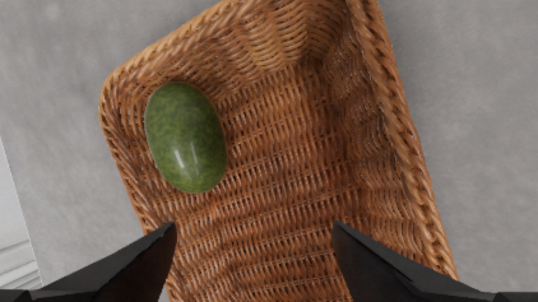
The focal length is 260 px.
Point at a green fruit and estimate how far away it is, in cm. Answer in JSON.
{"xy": [188, 166], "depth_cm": 18.3}
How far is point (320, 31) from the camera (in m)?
0.17
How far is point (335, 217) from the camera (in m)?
0.21
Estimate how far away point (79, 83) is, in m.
0.27
